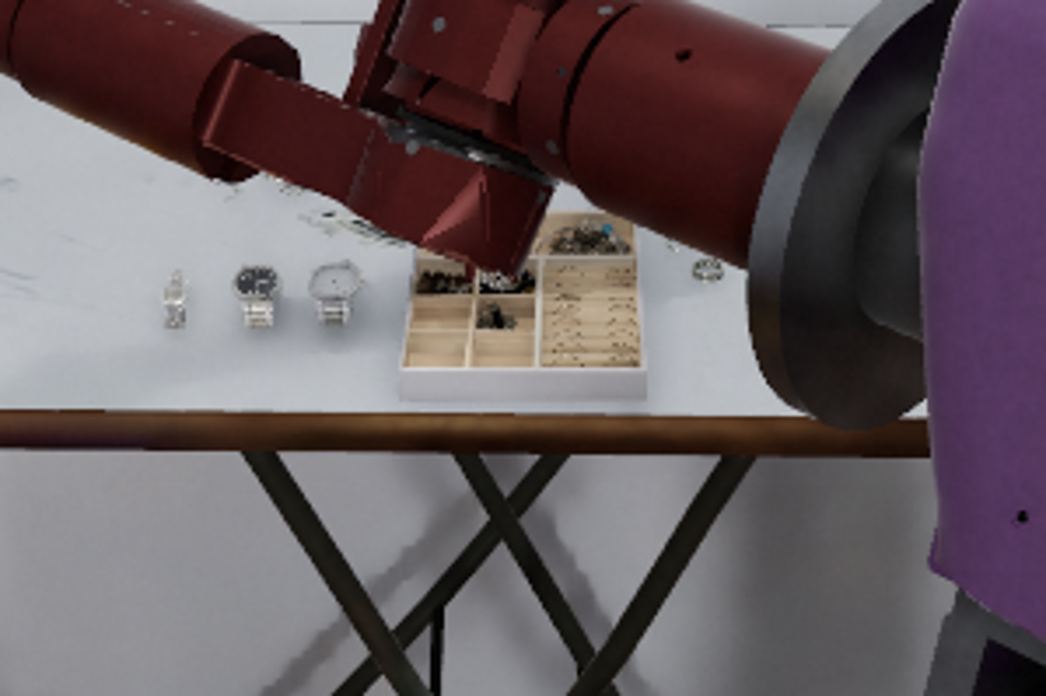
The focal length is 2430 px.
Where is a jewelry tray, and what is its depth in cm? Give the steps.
Location: (529, 375)
Edges: (405, 306), (642, 306)
Apparent size = 642 - 405 = 237 px
True size: about 15.6 cm
Depth = focal length * true size / apparent size = 2430 * 15.6 / 237 = 159.9 cm
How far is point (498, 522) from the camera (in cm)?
209.6
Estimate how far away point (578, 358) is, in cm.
153.6
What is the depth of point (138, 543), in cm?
231.4
